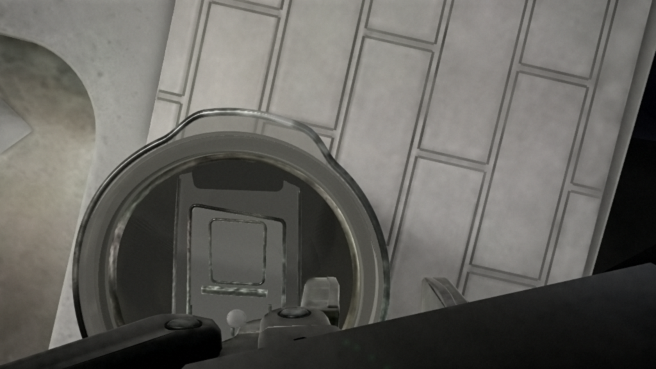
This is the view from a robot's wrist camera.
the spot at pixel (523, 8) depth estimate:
34 centimetres.
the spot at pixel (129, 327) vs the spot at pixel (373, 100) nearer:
The spot at pixel (129, 327).
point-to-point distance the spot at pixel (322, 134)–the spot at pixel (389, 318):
10 centimetres.
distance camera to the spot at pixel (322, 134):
34 centimetres.
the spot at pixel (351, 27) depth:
34 centimetres.
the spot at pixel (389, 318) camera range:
35 centimetres.
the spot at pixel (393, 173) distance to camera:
34 centimetres.
